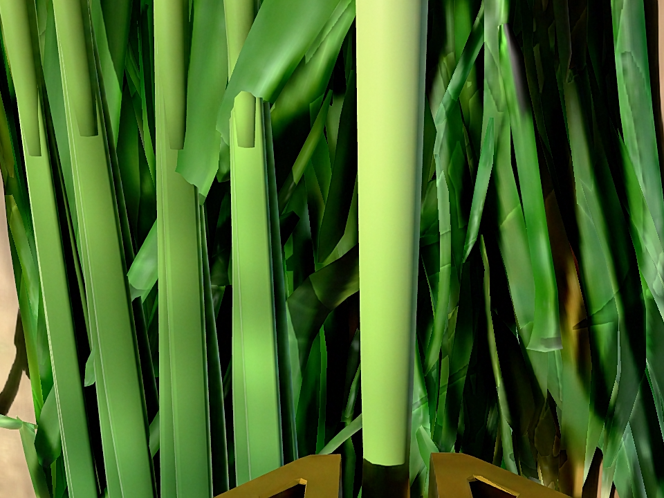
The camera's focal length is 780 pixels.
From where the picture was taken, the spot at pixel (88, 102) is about 0.14 metres away.
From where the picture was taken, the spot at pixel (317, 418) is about 0.20 metres away.
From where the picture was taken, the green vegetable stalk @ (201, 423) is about 0.17 metres away.
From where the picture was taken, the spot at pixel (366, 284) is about 0.08 metres away.
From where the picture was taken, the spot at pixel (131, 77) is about 0.18 metres away.
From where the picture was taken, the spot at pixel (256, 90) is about 0.13 metres away.
